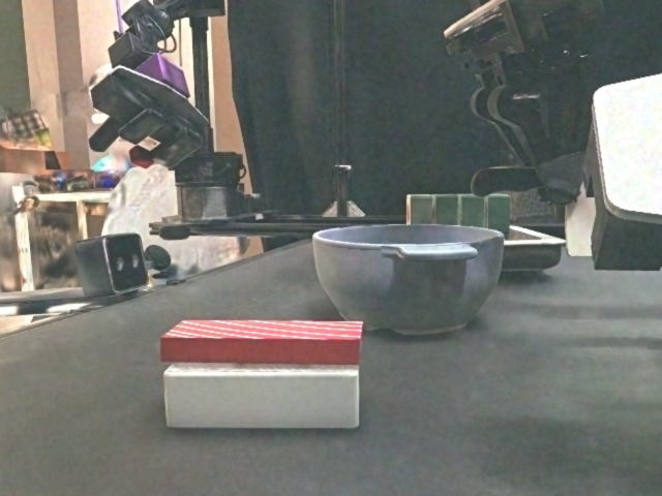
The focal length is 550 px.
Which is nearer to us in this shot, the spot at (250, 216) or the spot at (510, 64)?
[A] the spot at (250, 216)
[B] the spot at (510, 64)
B

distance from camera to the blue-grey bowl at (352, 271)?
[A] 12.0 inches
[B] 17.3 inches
A

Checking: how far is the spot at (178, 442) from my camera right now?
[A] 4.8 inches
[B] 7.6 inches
B

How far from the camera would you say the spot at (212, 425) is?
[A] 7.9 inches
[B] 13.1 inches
A

